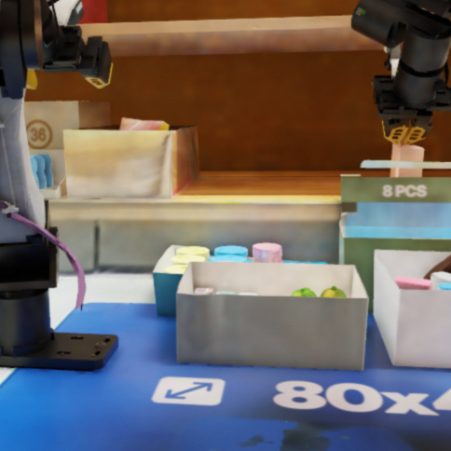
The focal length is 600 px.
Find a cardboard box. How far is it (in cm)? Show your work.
Location: (169, 173)
Edge pixels: (131, 130), (131, 198)
Span in pixels = 198 - 130 = 68 px
Real span ~ 10.4 cm
Distance = focal length * real span / span in pixels = 600 * 10.4 / 68 = 91.8 cm
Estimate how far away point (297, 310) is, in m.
0.603
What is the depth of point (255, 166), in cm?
129.7
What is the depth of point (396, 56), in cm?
87.4
